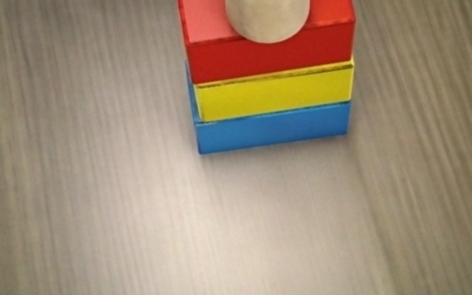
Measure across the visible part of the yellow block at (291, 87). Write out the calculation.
Physical span ≈ 5.9 cm
Edge pixels: (197, 106), (353, 76)
Span in pixels = √((353 − 197)² + (106 − 76)²) = 159 px
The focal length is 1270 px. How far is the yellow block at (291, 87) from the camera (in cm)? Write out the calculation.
Distance from the camera = focal length × physical span / span in pixels = 1270 × 5.9 / 159 = 47.1 cm
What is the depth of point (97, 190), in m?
0.515
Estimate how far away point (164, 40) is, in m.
0.542
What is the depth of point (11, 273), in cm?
50.1
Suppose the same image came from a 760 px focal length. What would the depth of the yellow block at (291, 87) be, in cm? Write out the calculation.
Distance from the camera = focal length × physical span / span in pixels = 760 × 5.9 / 159 = 28.2 cm
